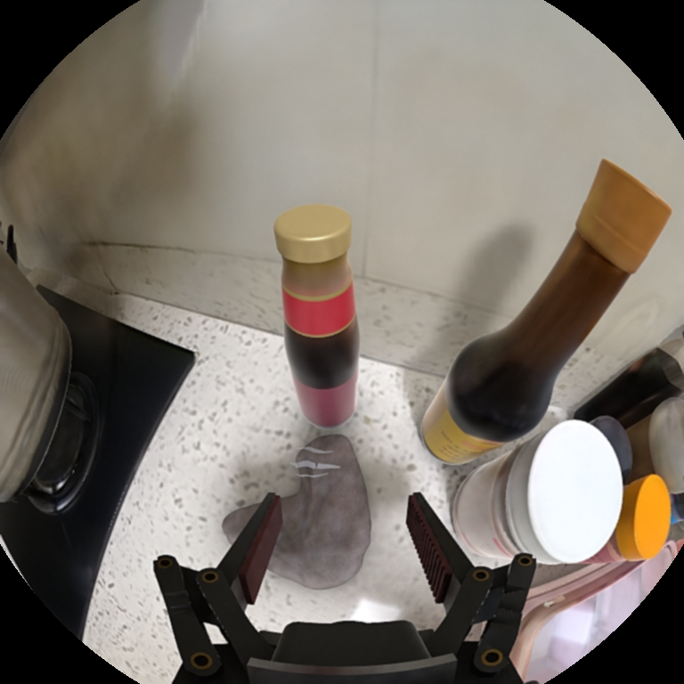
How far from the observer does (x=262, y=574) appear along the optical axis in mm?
89

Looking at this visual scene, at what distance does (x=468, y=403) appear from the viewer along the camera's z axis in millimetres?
144

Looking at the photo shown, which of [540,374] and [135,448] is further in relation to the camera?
[135,448]

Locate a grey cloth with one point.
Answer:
[332, 514]

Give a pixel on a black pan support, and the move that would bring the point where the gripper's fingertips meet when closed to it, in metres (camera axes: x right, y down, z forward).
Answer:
[77,410], offset (-0.298, -0.024, 0.049)

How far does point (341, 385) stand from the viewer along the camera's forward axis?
17.9 centimetres

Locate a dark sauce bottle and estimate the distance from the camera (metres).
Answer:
(518, 378), 0.119 metres

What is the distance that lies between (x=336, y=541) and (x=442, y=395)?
0.13 meters

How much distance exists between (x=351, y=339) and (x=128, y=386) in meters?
0.28

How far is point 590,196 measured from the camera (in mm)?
61

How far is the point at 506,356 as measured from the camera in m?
0.12

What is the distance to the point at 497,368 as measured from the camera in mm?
129

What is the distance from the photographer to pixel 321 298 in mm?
121

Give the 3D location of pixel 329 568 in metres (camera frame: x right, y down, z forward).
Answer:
(-0.010, 0.168, 0.154)

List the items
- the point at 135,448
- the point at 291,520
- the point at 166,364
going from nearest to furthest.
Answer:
1. the point at 291,520
2. the point at 135,448
3. the point at 166,364

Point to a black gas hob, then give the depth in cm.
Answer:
(133, 411), 23.8 cm

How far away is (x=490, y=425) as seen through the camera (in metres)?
0.14

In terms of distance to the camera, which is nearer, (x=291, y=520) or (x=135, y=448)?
(x=291, y=520)

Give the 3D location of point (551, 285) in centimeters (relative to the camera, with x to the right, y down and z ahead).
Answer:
(9.0, -2.4, 9.1)

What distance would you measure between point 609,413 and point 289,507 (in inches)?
12.38
